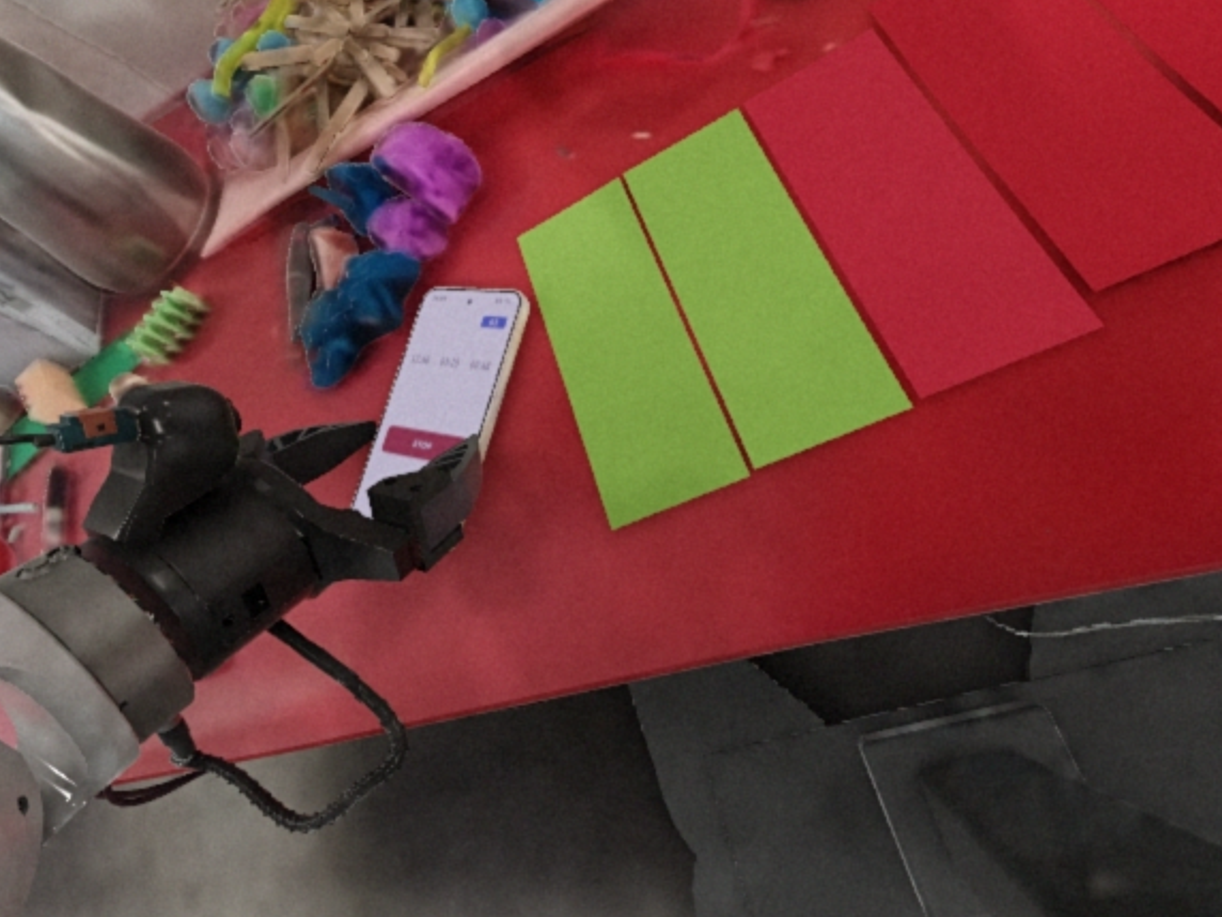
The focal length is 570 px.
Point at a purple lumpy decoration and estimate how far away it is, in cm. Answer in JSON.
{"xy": [398, 159], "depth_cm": 38.0}
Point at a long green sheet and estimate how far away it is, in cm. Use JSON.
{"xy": [637, 443], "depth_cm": 30.5}
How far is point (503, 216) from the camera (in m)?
0.387
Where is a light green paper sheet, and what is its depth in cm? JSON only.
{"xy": [757, 315], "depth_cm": 30.0}
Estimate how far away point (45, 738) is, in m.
0.198
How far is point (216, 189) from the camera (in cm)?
53.0
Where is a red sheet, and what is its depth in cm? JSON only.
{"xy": [1064, 73], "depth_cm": 27.4}
